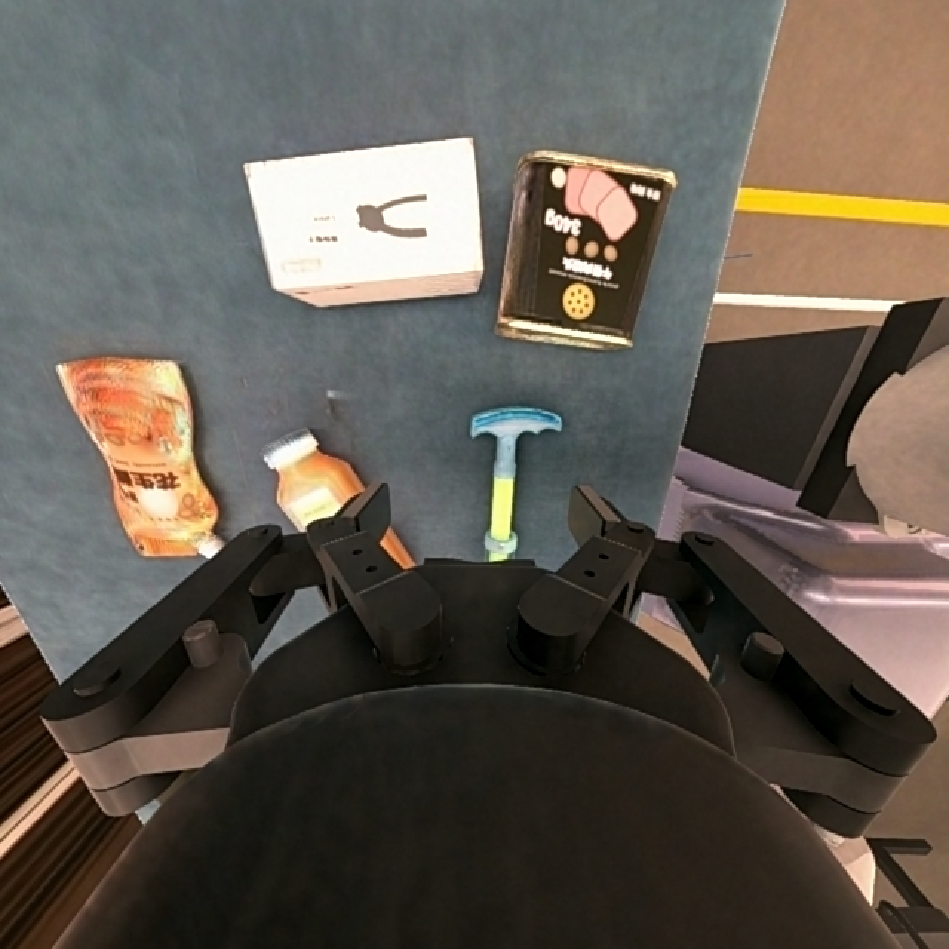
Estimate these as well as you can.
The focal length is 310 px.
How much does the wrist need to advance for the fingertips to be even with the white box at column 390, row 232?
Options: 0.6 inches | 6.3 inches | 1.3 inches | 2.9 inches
2.9 inches
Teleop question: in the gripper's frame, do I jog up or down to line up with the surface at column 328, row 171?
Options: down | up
up
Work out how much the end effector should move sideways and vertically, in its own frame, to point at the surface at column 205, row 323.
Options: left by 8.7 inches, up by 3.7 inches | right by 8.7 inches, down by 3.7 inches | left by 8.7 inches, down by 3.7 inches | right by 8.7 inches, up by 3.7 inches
left by 8.7 inches, up by 3.7 inches
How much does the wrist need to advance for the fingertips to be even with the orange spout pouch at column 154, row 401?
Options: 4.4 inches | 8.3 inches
4.4 inches
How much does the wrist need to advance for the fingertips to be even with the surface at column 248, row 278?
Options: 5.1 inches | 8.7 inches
5.1 inches
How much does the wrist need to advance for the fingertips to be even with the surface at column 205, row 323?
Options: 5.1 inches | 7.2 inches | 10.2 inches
5.1 inches
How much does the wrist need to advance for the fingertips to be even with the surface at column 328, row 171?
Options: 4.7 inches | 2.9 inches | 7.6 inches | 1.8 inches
2.9 inches
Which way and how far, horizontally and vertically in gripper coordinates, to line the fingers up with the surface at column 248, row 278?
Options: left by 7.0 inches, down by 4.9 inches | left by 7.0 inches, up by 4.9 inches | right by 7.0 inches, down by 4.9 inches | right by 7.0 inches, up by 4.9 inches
left by 7.0 inches, up by 4.9 inches
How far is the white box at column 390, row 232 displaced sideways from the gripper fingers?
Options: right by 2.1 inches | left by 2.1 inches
left by 2.1 inches
